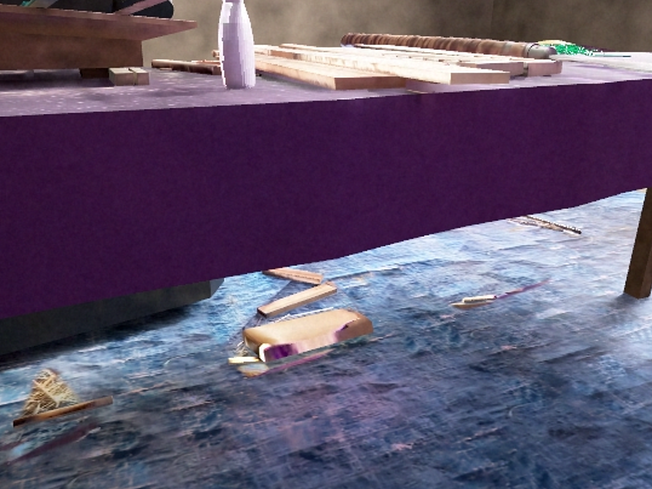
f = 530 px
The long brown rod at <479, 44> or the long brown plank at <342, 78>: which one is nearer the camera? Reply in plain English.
Looking at the long brown rod at <479, 44> and the long brown plank at <342, 78>, the camera sits closer to the long brown plank.

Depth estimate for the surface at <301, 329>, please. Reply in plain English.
From where the picture was taken, the surface at <301, 329> is about 1.060 metres away.

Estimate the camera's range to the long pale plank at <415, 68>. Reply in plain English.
The photo places the long pale plank at <415, 68> at a depth of 0.466 metres.

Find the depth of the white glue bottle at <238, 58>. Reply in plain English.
As far as I can tell, the white glue bottle at <238, 58> is 0.461 metres from the camera.

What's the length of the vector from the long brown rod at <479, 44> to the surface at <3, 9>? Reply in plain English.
The actual distance between the long brown rod at <479, 44> and the surface at <3, 9> is close to 0.612 metres.

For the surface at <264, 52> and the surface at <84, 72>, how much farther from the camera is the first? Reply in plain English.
The surface at <264, 52> is farther from the camera than the surface at <84, 72> by 0.278 metres.

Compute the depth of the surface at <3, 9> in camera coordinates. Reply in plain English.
The surface at <3, 9> has a depth from the camera of 0.433 metres.

